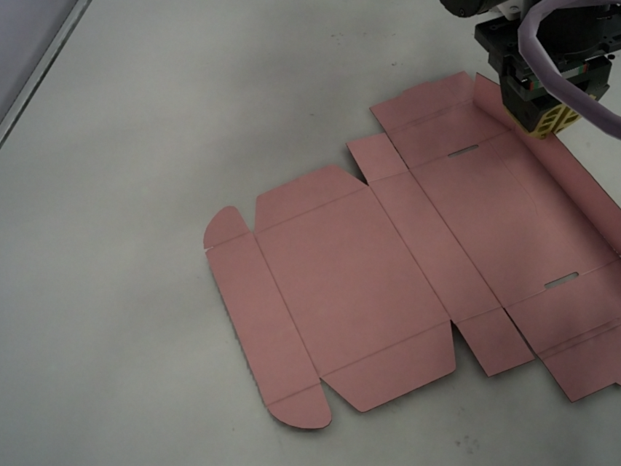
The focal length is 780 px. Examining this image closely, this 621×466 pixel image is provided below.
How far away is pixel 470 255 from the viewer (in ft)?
1.895

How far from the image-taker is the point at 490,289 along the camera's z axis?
557 millimetres

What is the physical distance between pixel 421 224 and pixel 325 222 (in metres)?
0.074

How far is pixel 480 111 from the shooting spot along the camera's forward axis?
665 millimetres

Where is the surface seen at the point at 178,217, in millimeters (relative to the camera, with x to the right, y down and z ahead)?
(-107, -13, 635)

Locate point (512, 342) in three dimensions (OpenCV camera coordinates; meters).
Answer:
(0.138, 0.075, 0.528)

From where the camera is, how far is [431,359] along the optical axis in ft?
1.719

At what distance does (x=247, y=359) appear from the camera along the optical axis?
0.544 metres

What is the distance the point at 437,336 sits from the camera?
0.534 metres

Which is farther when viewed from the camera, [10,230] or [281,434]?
[10,230]

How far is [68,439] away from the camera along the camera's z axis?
0.525 meters

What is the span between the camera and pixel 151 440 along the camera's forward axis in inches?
20.38

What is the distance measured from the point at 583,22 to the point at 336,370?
0.924 feet

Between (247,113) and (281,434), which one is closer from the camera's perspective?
(281,434)

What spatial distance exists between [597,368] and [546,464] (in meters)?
0.075

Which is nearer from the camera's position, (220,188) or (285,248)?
(285,248)

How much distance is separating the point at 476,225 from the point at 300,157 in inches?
6.40
